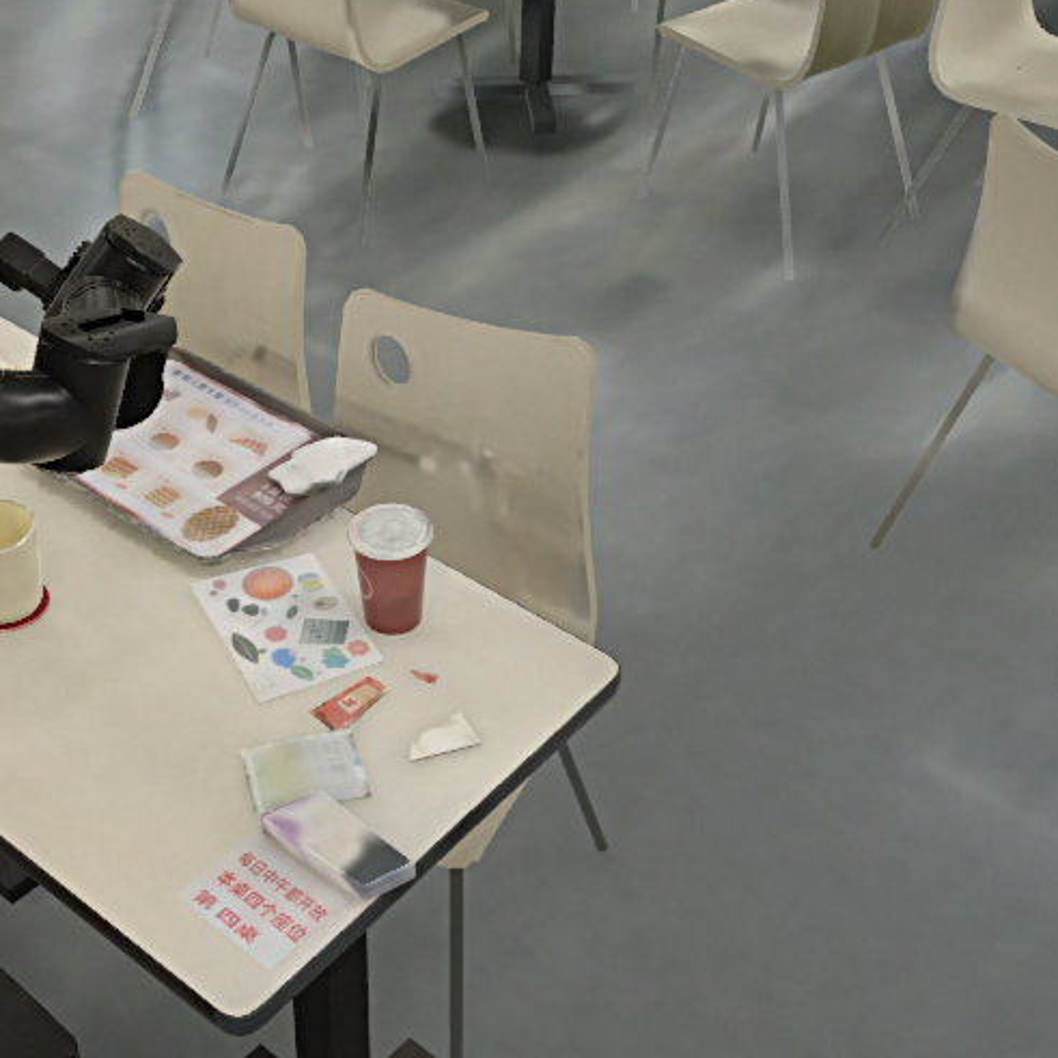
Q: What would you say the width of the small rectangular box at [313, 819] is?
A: 6 cm
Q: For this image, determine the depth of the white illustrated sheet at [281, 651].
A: 195 cm
